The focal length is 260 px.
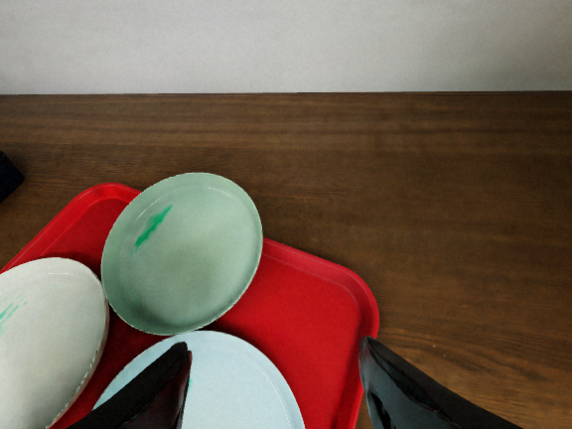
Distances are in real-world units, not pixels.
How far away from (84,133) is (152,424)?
54.6cm

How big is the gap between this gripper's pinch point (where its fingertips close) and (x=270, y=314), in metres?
0.186

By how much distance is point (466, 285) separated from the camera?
286mm

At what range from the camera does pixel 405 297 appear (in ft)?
0.919

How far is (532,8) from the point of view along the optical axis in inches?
14.42

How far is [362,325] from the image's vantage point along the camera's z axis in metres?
0.259

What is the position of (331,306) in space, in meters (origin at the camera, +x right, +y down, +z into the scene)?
(0.044, 0.094, 0.274)

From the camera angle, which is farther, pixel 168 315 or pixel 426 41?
pixel 426 41

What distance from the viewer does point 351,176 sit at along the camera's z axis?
14.62 inches

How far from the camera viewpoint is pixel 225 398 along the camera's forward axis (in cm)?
22.8

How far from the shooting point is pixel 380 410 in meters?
0.079

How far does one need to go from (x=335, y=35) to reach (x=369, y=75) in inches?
3.55

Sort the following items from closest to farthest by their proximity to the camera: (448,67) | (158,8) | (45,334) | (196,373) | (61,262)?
(196,373)
(45,334)
(61,262)
(158,8)
(448,67)

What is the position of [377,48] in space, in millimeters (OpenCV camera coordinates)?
(137, -255, 416)

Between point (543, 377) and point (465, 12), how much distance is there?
1.415ft

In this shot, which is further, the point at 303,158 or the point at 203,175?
the point at 303,158

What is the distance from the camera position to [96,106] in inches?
19.35

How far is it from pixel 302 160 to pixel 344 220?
0.116 metres

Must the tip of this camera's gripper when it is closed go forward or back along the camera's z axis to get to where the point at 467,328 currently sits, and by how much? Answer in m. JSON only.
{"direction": "forward", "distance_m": 0.171}

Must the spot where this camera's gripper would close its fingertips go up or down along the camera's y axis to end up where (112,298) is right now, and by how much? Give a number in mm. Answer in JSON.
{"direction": "down", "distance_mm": 39}

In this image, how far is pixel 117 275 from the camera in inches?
11.31

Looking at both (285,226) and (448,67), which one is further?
(448,67)

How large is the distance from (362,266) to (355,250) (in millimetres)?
20

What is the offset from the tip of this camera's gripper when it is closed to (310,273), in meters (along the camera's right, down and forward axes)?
(0.029, 0.015, 0.200)

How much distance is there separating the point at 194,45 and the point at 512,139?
19.85 inches

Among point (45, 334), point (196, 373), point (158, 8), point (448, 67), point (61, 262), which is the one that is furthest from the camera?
point (448, 67)

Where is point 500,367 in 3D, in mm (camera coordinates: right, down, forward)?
(185, 134, 246)
